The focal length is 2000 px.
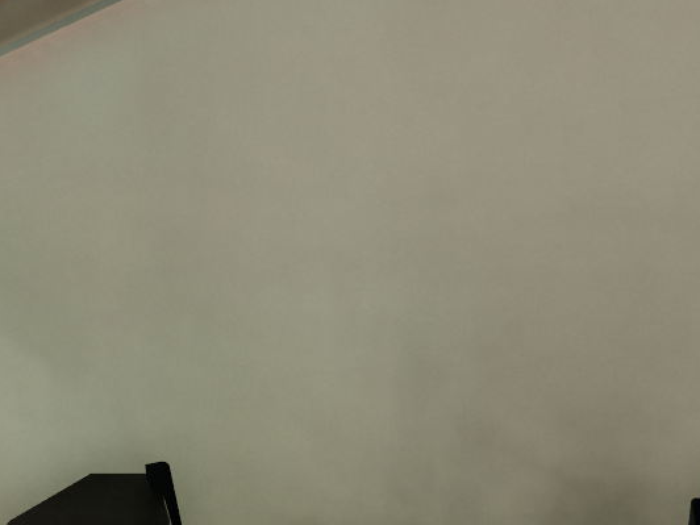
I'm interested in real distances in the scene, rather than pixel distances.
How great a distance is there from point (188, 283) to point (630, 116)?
0.117 feet

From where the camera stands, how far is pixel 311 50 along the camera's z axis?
0.469 feet

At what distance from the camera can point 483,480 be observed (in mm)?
162

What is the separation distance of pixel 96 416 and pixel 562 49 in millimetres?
48

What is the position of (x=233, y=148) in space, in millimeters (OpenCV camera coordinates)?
(-9, -8, 147)

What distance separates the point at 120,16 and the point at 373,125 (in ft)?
0.07

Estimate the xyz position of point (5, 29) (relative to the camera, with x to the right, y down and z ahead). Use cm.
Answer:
(-2.5, -1.7, 14.6)

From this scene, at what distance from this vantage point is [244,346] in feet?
0.51

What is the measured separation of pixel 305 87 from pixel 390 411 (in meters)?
0.03

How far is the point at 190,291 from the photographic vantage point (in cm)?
15.3

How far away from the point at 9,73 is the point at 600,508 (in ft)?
0.20

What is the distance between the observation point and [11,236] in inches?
5.95

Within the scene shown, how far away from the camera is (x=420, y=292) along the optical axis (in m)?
0.15

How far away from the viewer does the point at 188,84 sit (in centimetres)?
14.5

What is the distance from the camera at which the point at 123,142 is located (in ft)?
0.48

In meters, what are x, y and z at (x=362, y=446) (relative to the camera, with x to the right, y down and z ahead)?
(0.001, 0.015, 0.160)

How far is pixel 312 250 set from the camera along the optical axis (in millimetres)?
151
